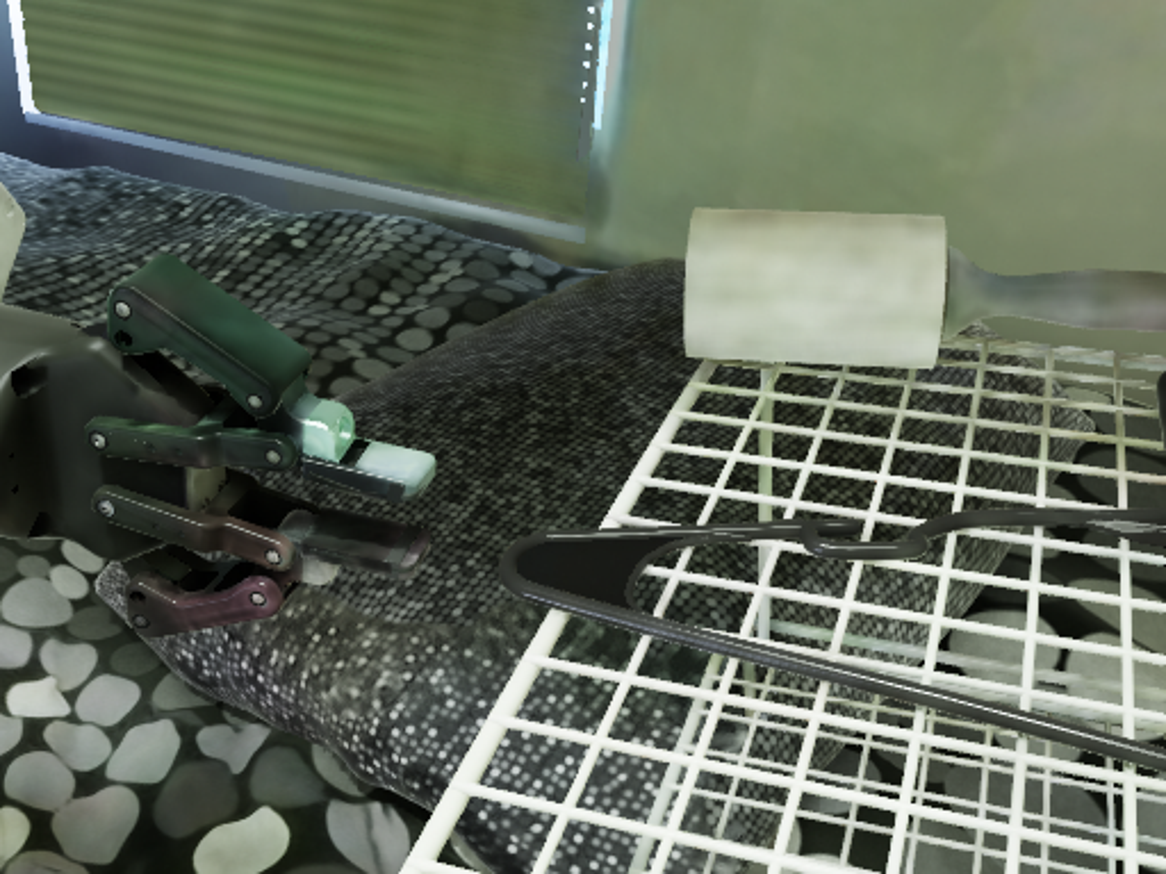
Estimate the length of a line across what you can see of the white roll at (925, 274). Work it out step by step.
True size ≈ 6.0 cm
Edge pixels: (922, 368), (927, 216)
Apparent size = √((927 − 922)² + (368 − 216)²) = 152 px
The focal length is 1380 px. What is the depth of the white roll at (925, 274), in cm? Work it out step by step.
Depth = focal length × true size ÷ apparent size = 1380 × 6.0 ÷ 152 = 54.5 cm
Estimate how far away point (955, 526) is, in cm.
45.1
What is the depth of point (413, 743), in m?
0.749
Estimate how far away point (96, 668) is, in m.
0.901
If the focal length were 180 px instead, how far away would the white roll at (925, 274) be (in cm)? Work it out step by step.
Depth = focal length × true size ÷ apparent size = 180 × 6.0 ÷ 152 = 7.1 cm
